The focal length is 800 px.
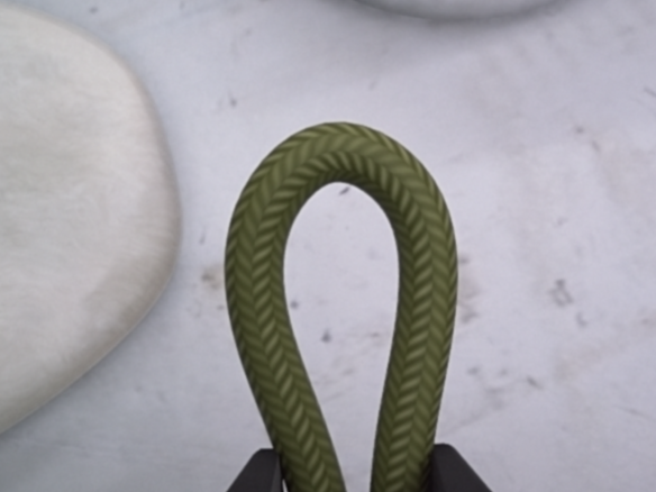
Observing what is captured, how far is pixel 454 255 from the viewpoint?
3.95 inches

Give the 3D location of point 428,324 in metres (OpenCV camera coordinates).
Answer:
(0.012, 0.010, 0.099)

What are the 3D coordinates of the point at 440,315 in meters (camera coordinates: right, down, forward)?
(0.014, 0.009, 0.099)

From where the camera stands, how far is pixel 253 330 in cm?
9.9

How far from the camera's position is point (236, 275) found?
0.098 meters

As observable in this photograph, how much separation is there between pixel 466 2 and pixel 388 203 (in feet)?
0.581

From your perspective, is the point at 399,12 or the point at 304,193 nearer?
the point at 304,193

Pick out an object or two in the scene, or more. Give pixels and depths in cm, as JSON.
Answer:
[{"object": "green loop keychain", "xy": [430, 339], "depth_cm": 9.9}]

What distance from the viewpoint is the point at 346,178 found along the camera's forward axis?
9.9cm

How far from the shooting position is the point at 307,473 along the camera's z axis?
101mm

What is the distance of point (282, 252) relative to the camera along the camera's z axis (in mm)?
100

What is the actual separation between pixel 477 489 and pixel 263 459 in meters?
0.027

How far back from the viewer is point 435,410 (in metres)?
0.100

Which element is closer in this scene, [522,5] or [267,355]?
[267,355]

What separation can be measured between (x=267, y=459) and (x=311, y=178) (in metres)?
0.035

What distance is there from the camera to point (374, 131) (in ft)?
0.324

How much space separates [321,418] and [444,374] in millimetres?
17
